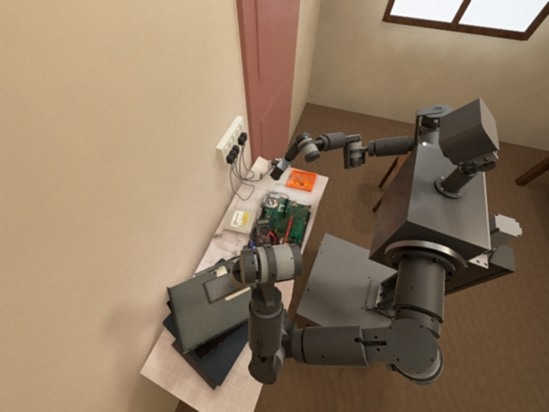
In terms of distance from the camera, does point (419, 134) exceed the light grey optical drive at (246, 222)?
no
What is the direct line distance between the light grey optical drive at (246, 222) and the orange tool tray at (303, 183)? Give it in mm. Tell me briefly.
Straight line: 373 mm.
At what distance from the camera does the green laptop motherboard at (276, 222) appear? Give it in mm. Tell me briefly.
Approximately 1062 mm.
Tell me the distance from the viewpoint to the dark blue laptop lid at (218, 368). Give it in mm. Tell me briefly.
Roughly 739 mm.
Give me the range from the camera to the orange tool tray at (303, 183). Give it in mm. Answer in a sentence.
The camera is 1209 mm from the orange tool tray at (303, 183).
